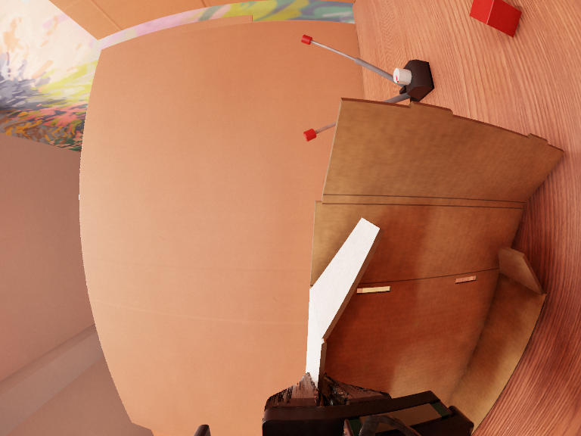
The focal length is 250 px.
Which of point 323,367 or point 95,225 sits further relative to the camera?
point 95,225

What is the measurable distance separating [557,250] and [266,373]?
70.0cm

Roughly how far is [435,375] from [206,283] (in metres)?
0.544

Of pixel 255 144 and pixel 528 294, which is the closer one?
pixel 528 294

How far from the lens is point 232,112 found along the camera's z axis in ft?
1.864

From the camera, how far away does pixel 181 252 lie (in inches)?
23.26

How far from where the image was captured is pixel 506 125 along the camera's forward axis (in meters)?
0.147

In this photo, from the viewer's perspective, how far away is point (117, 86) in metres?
0.567

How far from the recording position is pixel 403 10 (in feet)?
0.916

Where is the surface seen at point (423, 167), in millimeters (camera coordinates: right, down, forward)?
(66, -25, 111)

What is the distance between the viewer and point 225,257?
589 millimetres

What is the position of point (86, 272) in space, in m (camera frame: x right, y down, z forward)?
(-0.653, 0.173, 0.603)

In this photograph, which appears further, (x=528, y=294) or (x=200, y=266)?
(x=200, y=266)

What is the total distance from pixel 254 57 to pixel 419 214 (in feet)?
2.024

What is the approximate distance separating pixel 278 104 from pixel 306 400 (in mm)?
597

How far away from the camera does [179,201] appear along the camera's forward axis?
0.583m

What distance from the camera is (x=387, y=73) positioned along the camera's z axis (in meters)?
0.304
